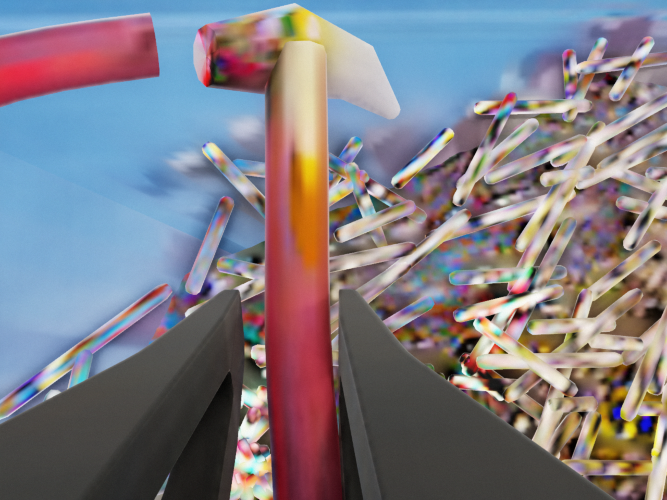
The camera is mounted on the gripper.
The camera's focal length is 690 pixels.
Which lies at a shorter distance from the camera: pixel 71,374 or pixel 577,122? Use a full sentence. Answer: Looking at pixel 71,374 and pixel 577,122, what sits nearer the lens is pixel 71,374.
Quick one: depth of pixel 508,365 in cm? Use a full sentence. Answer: The camera is separated from pixel 508,365 by 18.3 cm.
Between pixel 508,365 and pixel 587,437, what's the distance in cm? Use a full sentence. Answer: Measured in 3D, the distance from pixel 508,365 to pixel 587,437 is 3.0 cm.
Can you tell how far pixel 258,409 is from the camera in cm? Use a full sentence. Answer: The camera sees pixel 258,409 at a depth of 17.6 cm.
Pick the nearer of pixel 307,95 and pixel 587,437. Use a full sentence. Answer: Weighing pixel 307,95 against pixel 587,437 for camera distance, the nearer is pixel 307,95.
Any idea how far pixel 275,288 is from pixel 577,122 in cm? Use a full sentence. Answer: The distance separating pixel 275,288 and pixel 577,122 is roughly 14.6 cm.
